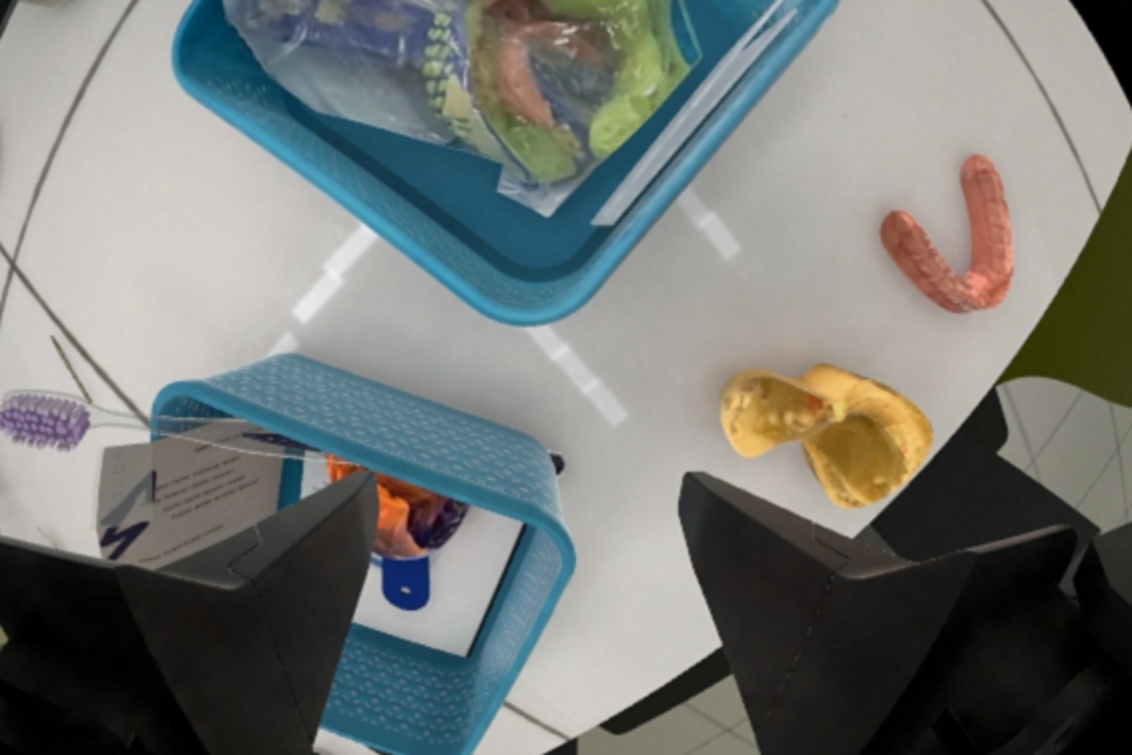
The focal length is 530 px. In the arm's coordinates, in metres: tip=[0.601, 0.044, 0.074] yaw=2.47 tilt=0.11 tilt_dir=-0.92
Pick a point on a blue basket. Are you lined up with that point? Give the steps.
Blue basket: pixel (356, 422)
Spot straight below the gripper: (543, 376)
Offset right in the image ≈ -0.058 m
Offset up in the image ≈ -0.004 m
Image right, in the arm's axes = (cos(yaw), sin(yaw)) = (cos(2.47), sin(2.47)) = (-0.783, 0.622)
Image up, in the arm's axes = (-sin(yaw), cos(yaw)) = (-0.622, -0.783)
Move = offset right * image right + offset up * image up = -0.058 * (-0.783, 0.622) + (-0.004) * (-0.622, -0.783) = (0.048, -0.033) m
Goal = tip + move = (0.601, 0.044) + (0.048, -0.033) = (0.649, 0.011) m
Length of the move = sqrt(0.048^2 + (-0.033)^2) = 0.058 m
Lined up (within 0.02 m)? 0.058 >= 0.02, so no
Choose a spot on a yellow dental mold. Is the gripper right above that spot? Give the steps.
Yellow dental mold: pixel (761, 410)
Spot straight below the gripper: (543, 376)
Offset right in the image ≈ 0.077 m
Offset up in the image ≈ 0.000 m
Image right, in the arm's axes = (cos(yaw), sin(yaw)) = (cos(2.47), sin(2.47)) = (-0.783, 0.622)
Image up, in the arm's axes = (-sin(yaw), cos(yaw)) = (-0.622, -0.783)
Move = offset right * image right + offset up * image up = 0.077 * (-0.783, 0.622) + 0.000 * (-0.622, -0.783) = (-0.060, 0.048) m
Goal = tip + move = (0.601, 0.044) + (-0.060, 0.048) = (0.541, 0.092) m
Length of the move = sqrt((-0.060)^2 + 0.048^2) = 0.077 m
Lined up (within 0.02 m)? 0.077 >= 0.02, so no
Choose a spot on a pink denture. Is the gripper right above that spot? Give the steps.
Pink denture: pixel (942, 288)
Spot straight below the gripper: (543, 376)
Offset right in the image ≈ 0.163 m
Offset up in the image ≈ 0.049 m
Image right, in the arm's axes = (cos(yaw), sin(yaw)) = (cos(2.47), sin(2.47)) = (-0.783, 0.622)
Image up, in the arm's axes = (-sin(yaw), cos(yaw)) = (-0.622, -0.783)
Move = offset right * image right + offset up * image up = 0.163 * (-0.783, 0.622) + 0.049 * (-0.622, -0.783) = (-0.158, 0.063) m
Goal = tip + move = (0.601, 0.044) + (-0.158, 0.063) = (0.443, 0.107) m
Length of the move = sqrt((-0.158)^2 + 0.063^2) = 0.170 m
Lined up (within 0.02 m)? 0.170 >= 0.02, so no
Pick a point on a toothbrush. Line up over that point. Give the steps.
Toothbrush: pixel (27, 410)
Spot straight below the gripper: (543, 376)
Offset right in the image ≈ -0.159 m
Offset up in the image ≈ 0.012 m (measured in the arm's xy plane; from this camera angle, the point appears below the landing spot)
Image right, in the arm's axes = (cos(yaw), sin(yaw)) = (cos(2.47), sin(2.47)) = (-0.783, 0.622)
Image up, in the arm's axes = (-sin(yaw), cos(yaw)) = (-0.622, -0.783)
Move = offset right * image right + offset up * image up = -0.159 * (-0.783, 0.622) + 0.012 * (-0.622, -0.783) = (0.117, -0.108) m
Goal = tip + move = (0.601, 0.044) + (0.117, -0.108) = (0.718, -0.064) m
Length of the move = sqrt(0.117^2 + (-0.108)^2) = 0.159 m
Already lined up (within 0.02 m)? 0.159 >= 0.02, so no
